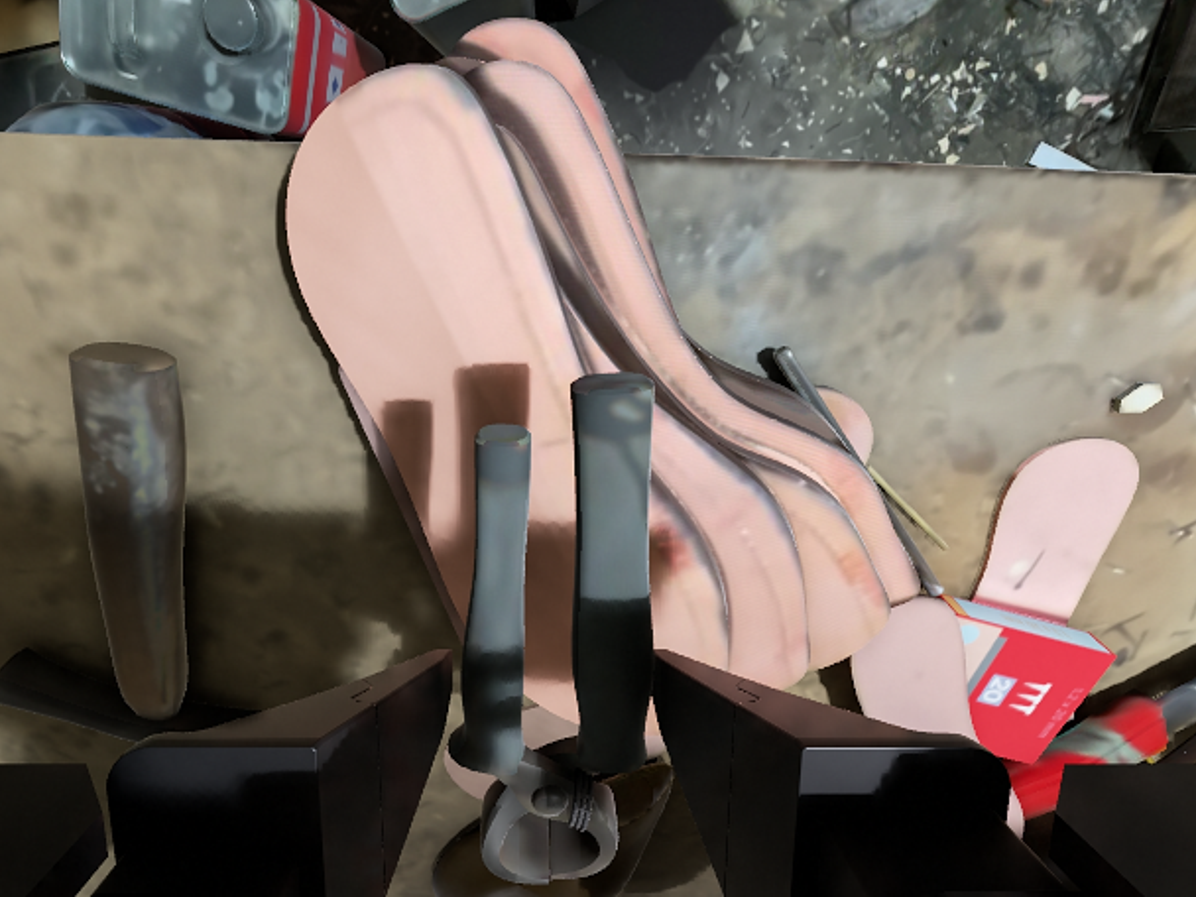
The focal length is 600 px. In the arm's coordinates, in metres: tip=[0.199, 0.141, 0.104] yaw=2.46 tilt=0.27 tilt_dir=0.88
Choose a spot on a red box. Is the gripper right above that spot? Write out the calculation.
Red box: pixel (1006, 659)
Where the gripper would land: (555, 536)
Error right in the picture ≈ 0.189 m
Error up in the picture ≈ -0.076 m
Picture right, in the arm's axes = (cos(yaw), sin(yaw)) = (cos(2.46), sin(2.46)) = (-0.777, 0.630)
Picture up, in the arm's axes = (-sin(yaw), cos(yaw)) = (-0.630, -0.777)
Move = error right × picture right + error up × picture up = 0.189 × (-0.777, 0.630) + (-0.076) × (-0.630, -0.777) = (-0.099, 0.178) m
Target = tip + move = (0.199, 0.141) + (-0.099, 0.178) = (0.100, 0.319) m
Length of the move = √((-0.099)² + 0.178²) = 0.204 m
Lined up (within 0.02 m)? 0.204 ≥ 0.02, so no
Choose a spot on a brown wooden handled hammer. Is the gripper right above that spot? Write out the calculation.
Brown wooden handled hammer: pixel (148, 648)
Where the gripper would land: (555, 536)
Error right in the picture ≈ -0.166 m
Error up in the picture ≈ -0.065 m
Picture right, in the arm's axes = (cos(yaw), sin(yaw)) = (cos(2.46), sin(2.46)) = (-0.777, 0.630)
Picture up, in the arm's axes = (-sin(yaw), cos(yaw)) = (-0.630, -0.777)
Move = error right × picture right + error up × picture up = -0.166 × (-0.777, 0.630) + (-0.065) × (-0.630, -0.777) = (0.170, -0.054) m
Target = tip + move = (0.199, 0.141) + (0.170, -0.054) = (0.369, 0.087) m
Length of the move = √(0.170² + (-0.054)²) = 0.178 m
Lined up (within 0.02 m)? 0.178 ≥ 0.02, so no
